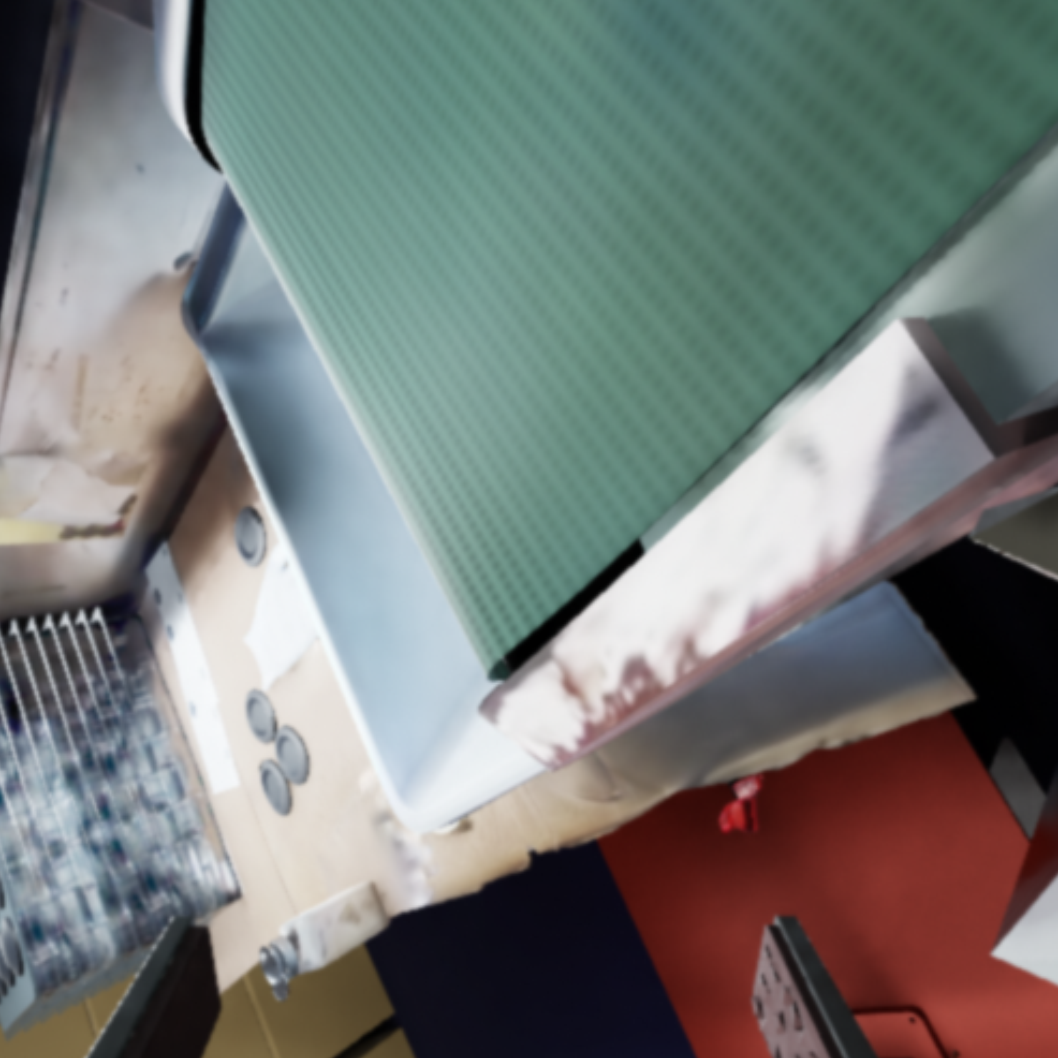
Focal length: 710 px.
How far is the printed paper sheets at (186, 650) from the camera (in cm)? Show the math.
Real size ≈ 33.3 cm
Opposite edges: (156, 552), (229, 789)
Size in the image = √((229 − 156)² + (789 − 552)²) = 248 px
Distance from the camera = focal length × real size ÷ size in the image = 710 × 33.3 ÷ 248 = 95.3 cm
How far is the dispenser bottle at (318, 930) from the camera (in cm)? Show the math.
Real size ≈ 4.9 cm
Opposite edges: (305, 912), (337, 956)
Size in the image = √((337 − 305)² + (956 − 912)²) = 54 px
Distance from the camera = focal length × real size ÷ size in the image = 710 × 4.9 ÷ 54 = 64.4 cm
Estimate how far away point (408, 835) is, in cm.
66.1
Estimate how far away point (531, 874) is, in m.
1.62
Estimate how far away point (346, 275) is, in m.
0.28
